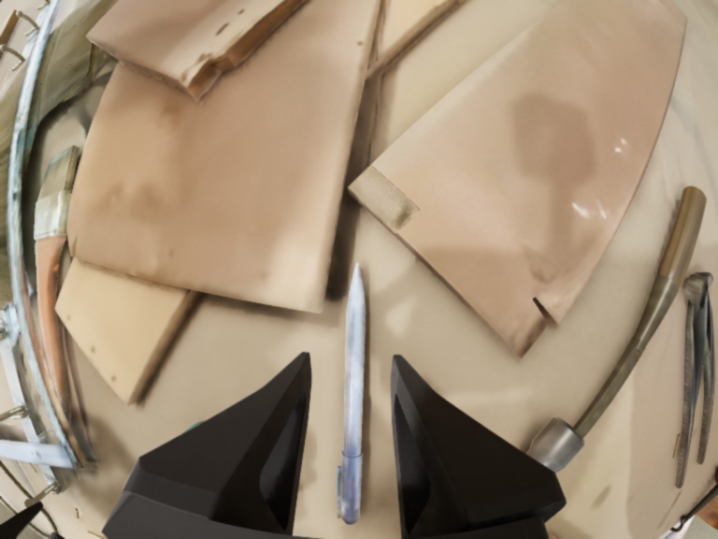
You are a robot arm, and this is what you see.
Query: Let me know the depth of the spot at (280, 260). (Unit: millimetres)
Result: 130 mm
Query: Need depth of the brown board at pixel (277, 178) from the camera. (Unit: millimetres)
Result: 131 mm
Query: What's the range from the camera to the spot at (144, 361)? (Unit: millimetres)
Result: 137 mm
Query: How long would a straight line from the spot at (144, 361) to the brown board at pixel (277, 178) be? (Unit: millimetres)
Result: 123 mm
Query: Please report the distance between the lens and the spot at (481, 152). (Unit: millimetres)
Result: 136 mm
